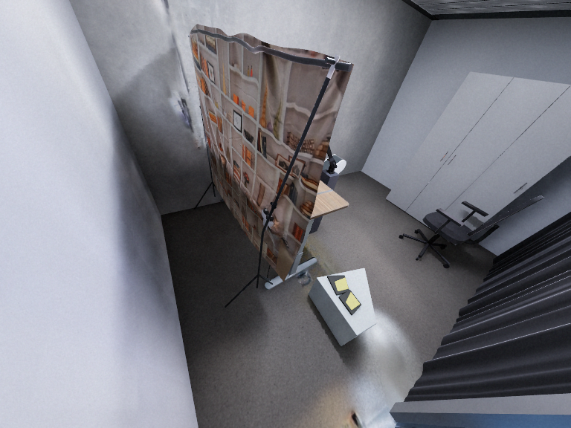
(1) Give the depth of point [303, 330] relative to the camera.
Solution: 1.48 m.
(2) Give the depth of the light grey box at [342, 315] relative to the camera.
Solution: 1.31 m.
(3) Give the depth of point [277, 238] relative to the camera.
Solution: 1.14 m.
(4) Give the depth of point [367, 368] relative to the camera.
Solution: 1.35 m.
(5) Give the depth of point [8, 255] relative to the camera.
Solution: 0.28 m.
